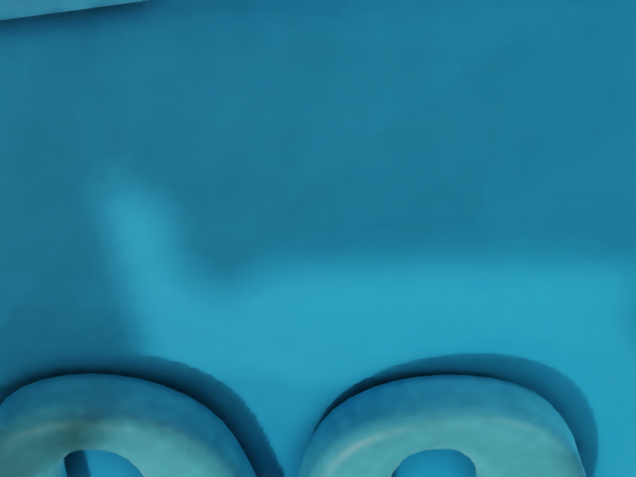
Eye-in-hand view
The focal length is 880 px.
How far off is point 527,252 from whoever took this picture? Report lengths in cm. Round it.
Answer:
Roughly 9 centimeters
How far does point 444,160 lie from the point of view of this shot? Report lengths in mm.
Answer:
Roughly 83 millimeters
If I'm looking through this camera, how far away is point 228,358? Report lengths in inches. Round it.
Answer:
Roughly 4 inches
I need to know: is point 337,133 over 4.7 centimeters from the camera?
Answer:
Yes
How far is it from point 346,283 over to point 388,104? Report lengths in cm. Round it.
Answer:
Roughly 2 centimeters
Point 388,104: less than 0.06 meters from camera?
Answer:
No
